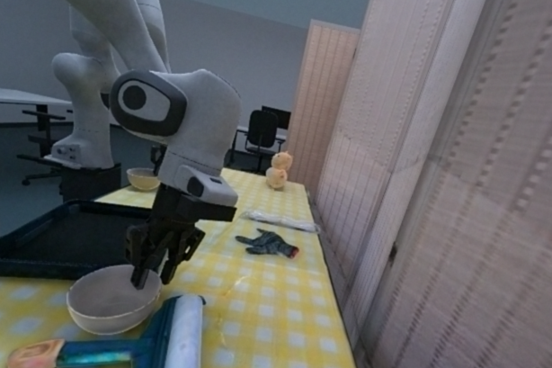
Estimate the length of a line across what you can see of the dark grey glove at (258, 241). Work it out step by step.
Actual size ~ 16.7 cm
Endpoints: (235, 239), (294, 246)
Size in pixels = sqrt((294 - 235)**2 + (246 - 239)**2) = 59 px
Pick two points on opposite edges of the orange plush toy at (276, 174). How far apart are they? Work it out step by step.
Actual size ~ 18.6 cm
Endpoints: (272, 188), (283, 153)
Size in pixels = sqrt((283 - 272)**2 + (188 - 153)**2) = 37 px
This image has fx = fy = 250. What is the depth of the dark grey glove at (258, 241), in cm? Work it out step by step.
Depth = focal length * actual size / size in pixels = 250 * 16.7 / 59 = 70.8 cm
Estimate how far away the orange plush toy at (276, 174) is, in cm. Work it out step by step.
Depth = focal length * actual size / size in pixels = 250 * 18.6 / 37 = 125.7 cm
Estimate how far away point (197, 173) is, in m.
0.356
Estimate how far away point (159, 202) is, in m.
0.375
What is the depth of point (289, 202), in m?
1.119
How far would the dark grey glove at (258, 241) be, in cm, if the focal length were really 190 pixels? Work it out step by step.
Depth = focal length * actual size / size in pixels = 190 * 16.7 / 59 = 53.8 cm
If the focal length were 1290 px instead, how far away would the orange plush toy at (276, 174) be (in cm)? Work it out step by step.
Depth = focal length * actual size / size in pixels = 1290 * 18.6 / 37 = 648.5 cm
